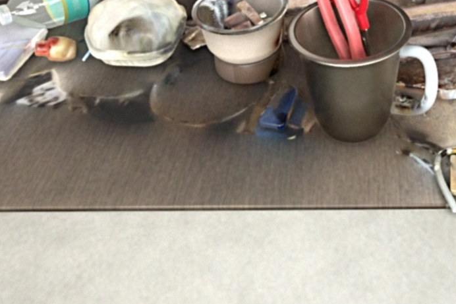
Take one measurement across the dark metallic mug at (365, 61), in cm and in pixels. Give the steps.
True size ~ 13.3 cm
Edges: (307, 83), (415, 44)
Apparent size = sqrt((415 - 307)**2 + (83 - 44)**2) = 115 px
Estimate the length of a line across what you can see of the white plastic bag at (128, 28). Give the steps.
True size ~ 15.1 cm
Edges: (87, 24), (182, 34)
Apparent size = sqrt((182 - 87)**2 + (34 - 24)**2) = 96 px
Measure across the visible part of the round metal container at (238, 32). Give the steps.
True size ~ 11.7 cm
Edges: (202, 32), (285, 32)
Apparent size = 285 - 202 = 83 px
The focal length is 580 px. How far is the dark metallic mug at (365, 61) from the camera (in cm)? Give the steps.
Distance from the camera = focal length * true size / apparent size = 580 * 13.3 / 115 = 67.1 cm
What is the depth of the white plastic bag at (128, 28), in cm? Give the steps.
Distance from the camera = focal length * true size / apparent size = 580 * 15.1 / 96 = 91.2 cm
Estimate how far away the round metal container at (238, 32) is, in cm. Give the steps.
Distance from the camera = focal length * true size / apparent size = 580 * 11.7 / 83 = 81.8 cm
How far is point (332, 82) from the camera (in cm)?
65.3
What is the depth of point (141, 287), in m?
0.607
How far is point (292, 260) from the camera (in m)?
0.614
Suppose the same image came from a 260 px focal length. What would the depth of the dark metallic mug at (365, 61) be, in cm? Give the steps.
Distance from the camera = focal length * true size / apparent size = 260 * 13.3 / 115 = 30.1 cm
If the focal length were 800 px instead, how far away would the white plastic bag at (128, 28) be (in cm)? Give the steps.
Distance from the camera = focal length * true size / apparent size = 800 * 15.1 / 96 = 125.8 cm
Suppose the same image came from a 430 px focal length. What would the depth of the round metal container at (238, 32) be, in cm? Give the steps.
Distance from the camera = focal length * true size / apparent size = 430 * 11.7 / 83 = 60.6 cm
